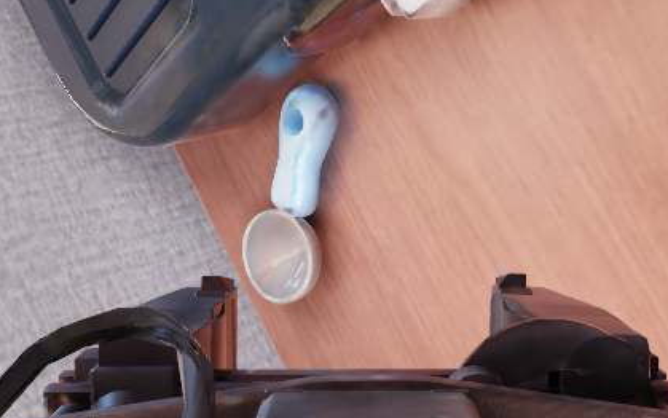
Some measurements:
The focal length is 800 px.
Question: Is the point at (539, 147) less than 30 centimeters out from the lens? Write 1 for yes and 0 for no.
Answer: 1

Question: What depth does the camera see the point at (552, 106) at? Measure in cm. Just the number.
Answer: 23.9

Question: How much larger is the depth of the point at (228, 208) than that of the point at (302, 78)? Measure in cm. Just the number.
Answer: 4.6

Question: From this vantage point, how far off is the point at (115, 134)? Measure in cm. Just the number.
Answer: 30.8

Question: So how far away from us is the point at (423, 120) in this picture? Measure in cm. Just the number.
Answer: 27.0

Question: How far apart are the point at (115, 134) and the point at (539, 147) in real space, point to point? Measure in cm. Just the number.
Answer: 15.9

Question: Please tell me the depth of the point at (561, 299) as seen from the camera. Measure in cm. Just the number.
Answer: 14.7

